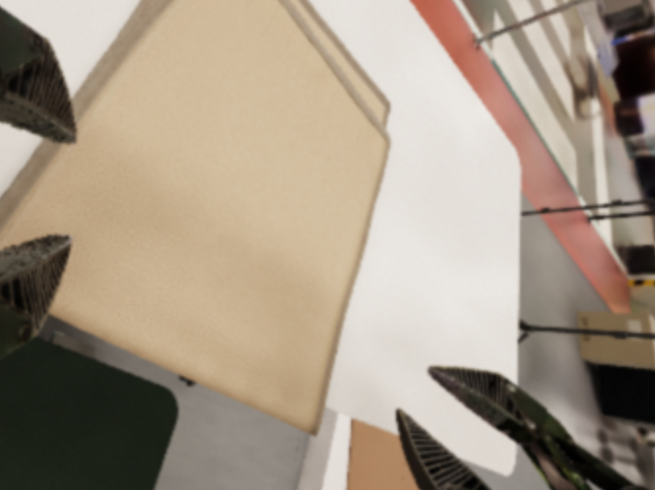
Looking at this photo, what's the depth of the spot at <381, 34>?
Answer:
approx. 598 mm
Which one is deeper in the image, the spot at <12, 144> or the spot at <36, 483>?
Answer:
the spot at <36, 483>
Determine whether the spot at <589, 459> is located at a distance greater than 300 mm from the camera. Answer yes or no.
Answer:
yes
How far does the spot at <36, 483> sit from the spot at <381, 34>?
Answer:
approx. 844 mm
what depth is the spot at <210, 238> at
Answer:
approx. 336 mm
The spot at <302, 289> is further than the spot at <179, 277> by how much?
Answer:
approx. 114 mm
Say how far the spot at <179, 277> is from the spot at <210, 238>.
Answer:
approx. 44 mm
